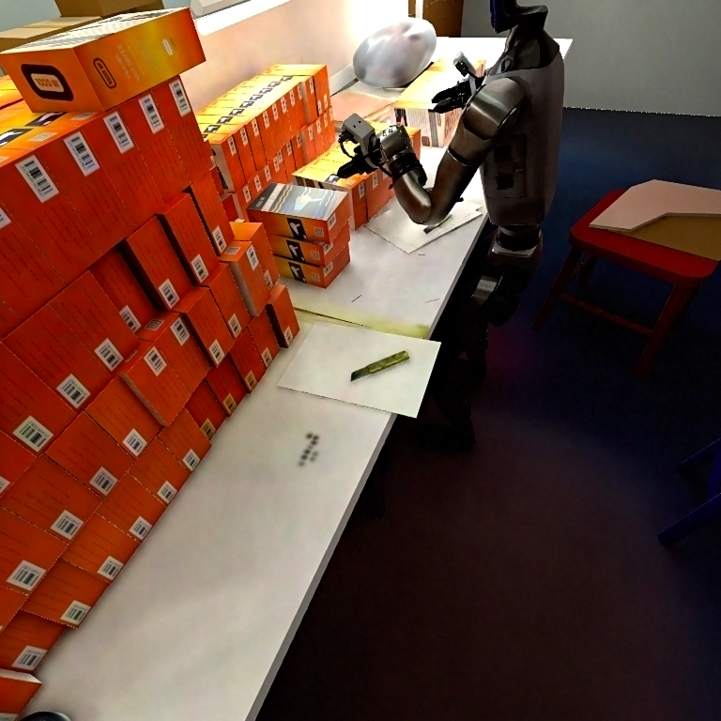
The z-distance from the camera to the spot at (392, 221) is 42.5 inches.
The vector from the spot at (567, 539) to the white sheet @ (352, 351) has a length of 37.1 inches.
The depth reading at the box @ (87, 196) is 17.0 inches.
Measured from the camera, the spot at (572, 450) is 56.0 inches away.
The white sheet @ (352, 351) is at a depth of 30.9 inches.
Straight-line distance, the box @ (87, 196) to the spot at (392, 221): 30.2 inches.
